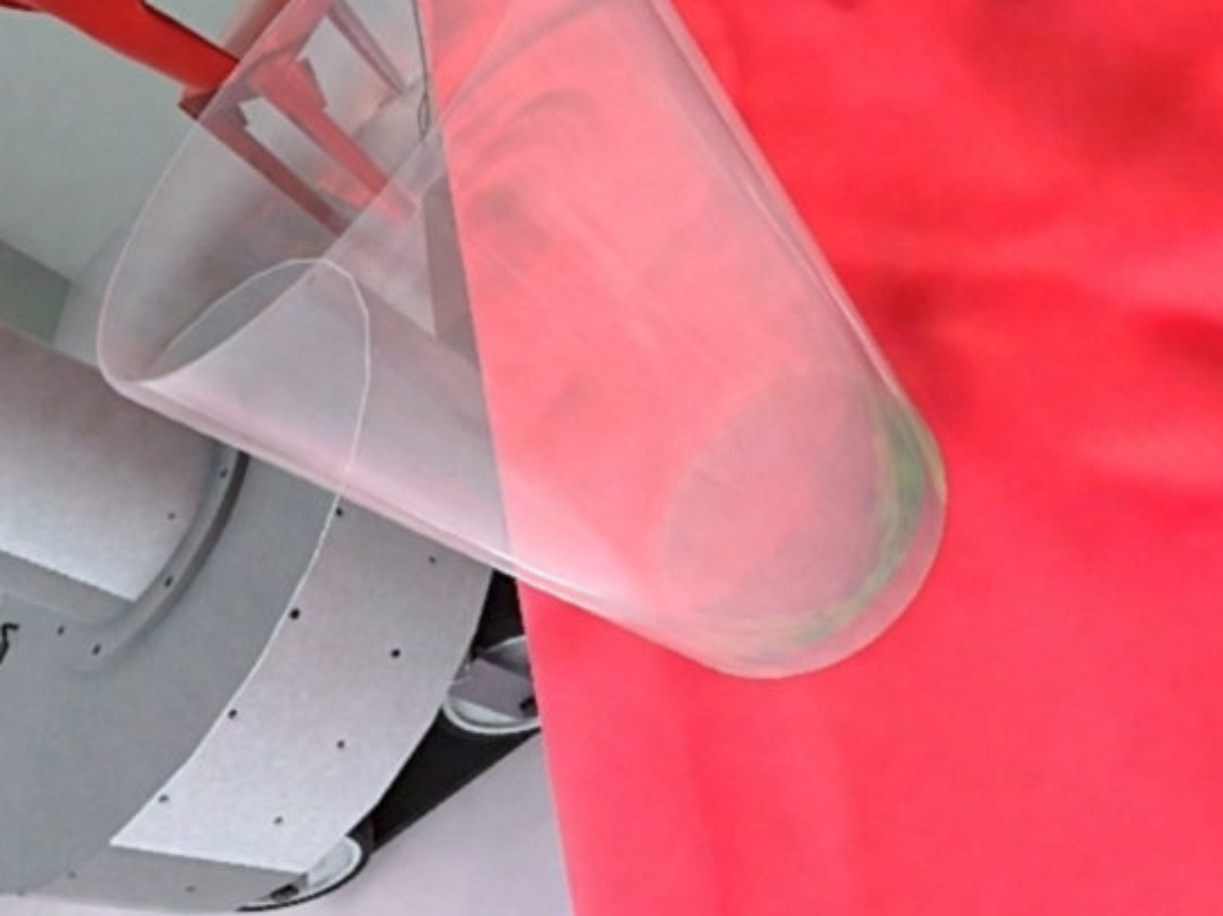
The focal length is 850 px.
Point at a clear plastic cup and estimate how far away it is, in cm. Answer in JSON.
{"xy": [679, 446], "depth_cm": 6.9}
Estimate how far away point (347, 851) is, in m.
0.81
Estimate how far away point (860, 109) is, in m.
0.15
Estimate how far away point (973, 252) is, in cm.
12.4
